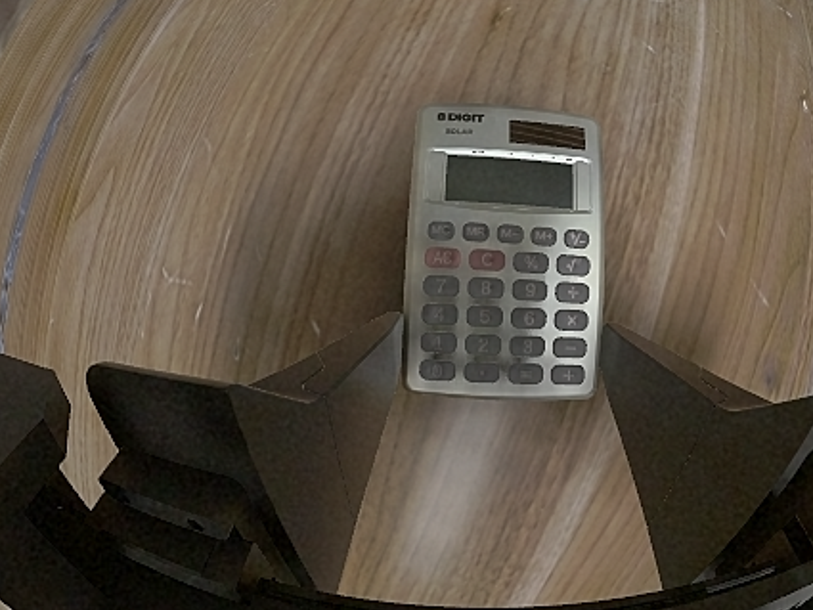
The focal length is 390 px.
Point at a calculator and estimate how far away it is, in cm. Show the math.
Position in the image: (544, 180)
Edges: (407, 247), (604, 257)
Size in pixels = sqrt((604 - 407)^2 + (257 - 247)^2) = 197 px
True size: about 5.6 cm
Depth = focal length * true size / size in pixels = 390 * 5.6 / 197 = 11.1 cm
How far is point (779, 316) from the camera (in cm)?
13.5
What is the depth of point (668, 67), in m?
0.136
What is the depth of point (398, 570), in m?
0.132
